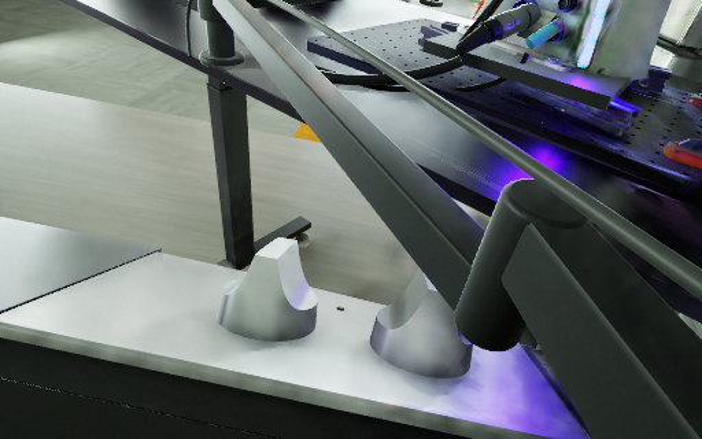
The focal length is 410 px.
Operator: Depth ordering question: the range knob at (281, 305) in front of the point at (486, 250) relative to the camera?
Robot: no
Operator: Depth ordering question: the point at (40, 323) in front of the point at (183, 266) relative to the camera?
Robot: yes
Operator: Depth ordering question: the point at (403, 408) in front of the point at (407, 369) relative to the camera?
Robot: yes
Operator: Depth ordering question: the point at (446, 262) in front of the point at (383, 85) relative to the camera?
Robot: yes
Operator: The point at (486, 250) to the range knob at (281, 305), how far? (in meters) Round it. Number only.
Robot: 0.10
Operator: What's the straight distance from the point at (40, 323) over to the point at (183, 266)? (in meters) Round it. Number only.
Robot: 0.10
Operator: how far between the point at (446, 262) and the point at (407, 369)
(in meters) Round it. Number only.
Robot: 0.07
Operator: Based on this photo, what's the distance between the point at (383, 85) and the point at (403, 408)? (in meters) Round it. Number only.
Robot: 0.37
